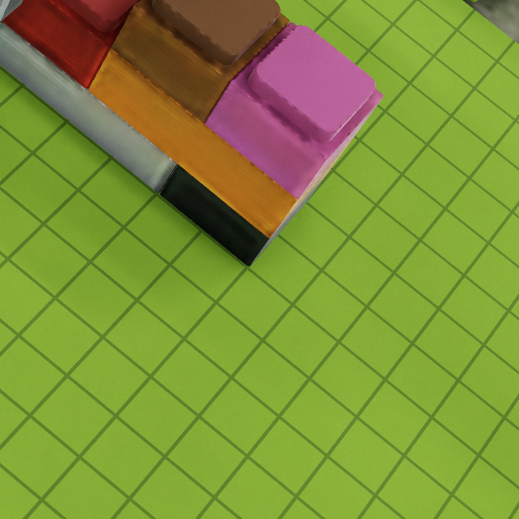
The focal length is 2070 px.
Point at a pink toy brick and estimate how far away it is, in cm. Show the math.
Position in the image: (305, 111)
Edges: (250, 161), (339, 51)
Span in the image = sqrt((339 - 250)^2 + (161 - 51)^2) = 141 px
Physical span: about 3.7 cm
Depth = focal length * physical span / span in the image = 2070 * 3.7 / 141 = 54.3 cm
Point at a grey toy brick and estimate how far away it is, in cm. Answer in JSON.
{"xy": [29, 70], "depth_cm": 56.8}
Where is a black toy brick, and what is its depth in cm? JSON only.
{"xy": [186, 196], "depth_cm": 56.2}
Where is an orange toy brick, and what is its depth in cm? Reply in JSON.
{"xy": [156, 107], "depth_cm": 54.9}
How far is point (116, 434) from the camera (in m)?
0.52
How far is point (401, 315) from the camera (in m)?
0.57
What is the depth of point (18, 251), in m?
0.54
